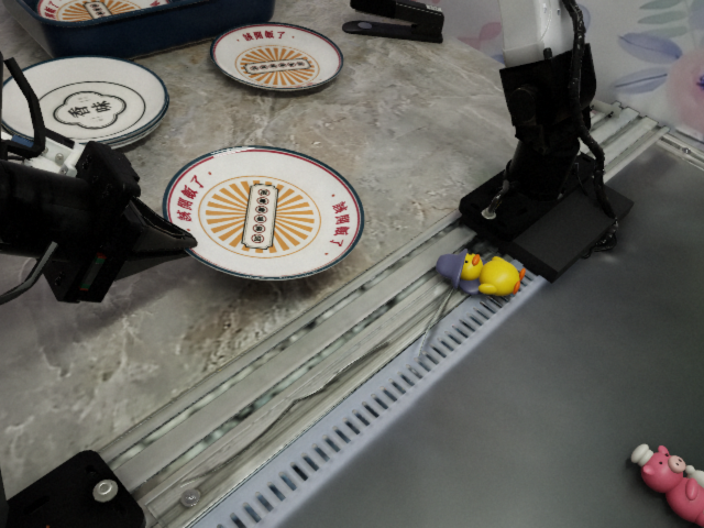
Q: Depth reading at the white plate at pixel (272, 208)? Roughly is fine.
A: about 58 centimeters
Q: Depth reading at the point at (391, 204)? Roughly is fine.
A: about 68 centimeters
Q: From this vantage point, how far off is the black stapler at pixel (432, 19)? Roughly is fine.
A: about 93 centimeters
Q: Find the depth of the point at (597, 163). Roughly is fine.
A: about 67 centimeters
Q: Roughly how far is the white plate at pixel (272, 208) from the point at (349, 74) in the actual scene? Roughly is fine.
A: about 36 centimeters
